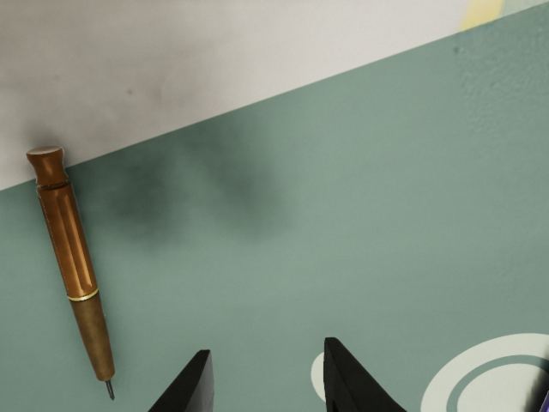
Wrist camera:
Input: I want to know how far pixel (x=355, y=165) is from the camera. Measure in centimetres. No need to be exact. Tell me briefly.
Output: 12 cm.
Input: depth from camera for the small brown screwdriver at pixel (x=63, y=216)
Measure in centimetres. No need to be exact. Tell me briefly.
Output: Looks like 12 cm.
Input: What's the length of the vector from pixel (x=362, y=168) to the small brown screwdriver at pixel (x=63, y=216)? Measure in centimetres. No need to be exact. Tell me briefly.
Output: Just about 9 cm.
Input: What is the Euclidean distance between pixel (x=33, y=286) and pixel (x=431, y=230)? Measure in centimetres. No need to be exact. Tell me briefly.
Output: ~14 cm
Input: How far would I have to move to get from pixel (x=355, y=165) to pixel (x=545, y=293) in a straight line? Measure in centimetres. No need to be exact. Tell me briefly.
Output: Roughly 9 cm.
